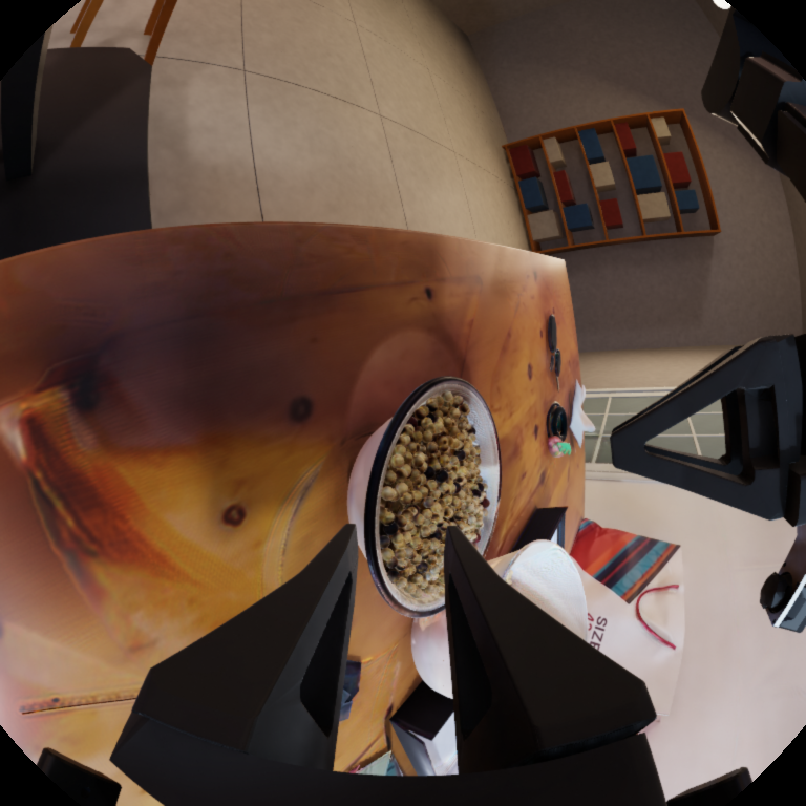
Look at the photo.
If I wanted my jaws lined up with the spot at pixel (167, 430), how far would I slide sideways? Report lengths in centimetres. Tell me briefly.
7.9 centimeters to the left or so.
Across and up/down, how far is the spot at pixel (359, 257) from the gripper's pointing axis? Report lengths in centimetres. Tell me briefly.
You'd move 2.4 centimeters to the left and 8.1 centimeters up.
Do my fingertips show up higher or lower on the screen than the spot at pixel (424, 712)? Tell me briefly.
In the shot, the fingertips appear higher than the spot at pixel (424, 712).
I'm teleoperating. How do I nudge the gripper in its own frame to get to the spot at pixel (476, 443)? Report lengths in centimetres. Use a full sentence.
Go 4.3 centimeters to the right, 2.3 centimeters down and 10.1 centimeters forward.
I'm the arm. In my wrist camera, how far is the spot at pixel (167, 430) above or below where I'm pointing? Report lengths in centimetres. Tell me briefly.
Should be 3.2 centimeters up.
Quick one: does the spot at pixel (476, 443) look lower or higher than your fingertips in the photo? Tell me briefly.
The spot at pixel (476, 443) is higher in the photo.
